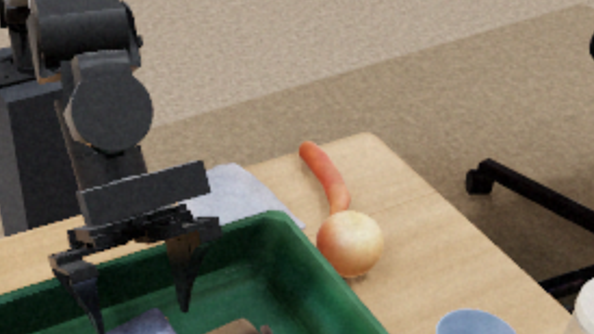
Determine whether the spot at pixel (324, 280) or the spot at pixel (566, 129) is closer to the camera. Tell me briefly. the spot at pixel (324, 280)
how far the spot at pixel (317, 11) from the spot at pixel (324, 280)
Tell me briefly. Looks like 1.73m.
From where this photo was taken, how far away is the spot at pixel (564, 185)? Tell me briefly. Approximately 1.80m.
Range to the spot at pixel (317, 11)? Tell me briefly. It's roughly 2.39m from the lens.
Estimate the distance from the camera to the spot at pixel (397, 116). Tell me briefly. It's about 1.97m away.
